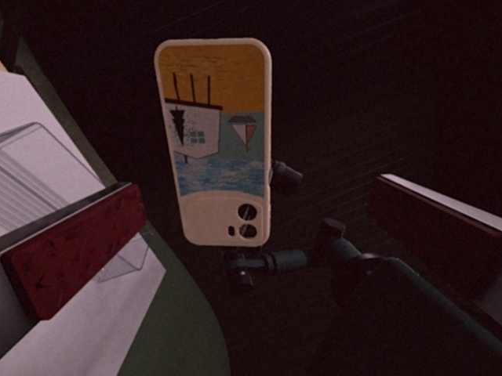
Input: Sideways move to line up with the phone case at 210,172, please. (Unit: cm) No need to be exact.
Output: 4 centimetres left
Input: How much lateral travel brings the tool tip in line with the spot at 489,329 in cm? No need to be exact.
Output: 34 centimetres right
Input: the move, not forward, that aims the claw at the spot at 199,224 in cm? No need to be exact.
Output: 5 centimetres left, then 6 centimetres down
Input: which direction should the robot hand go, and how much, to face the spot at 203,103 straight on
(Unit: cm) No need to be exact.
Output: 4 centimetres left, then 4 centimetres up
Input: What vertical correction in the tool frame aligns the tool tip with the spot at 489,329 in cm? No need to be exact.
Output: 26 centimetres down
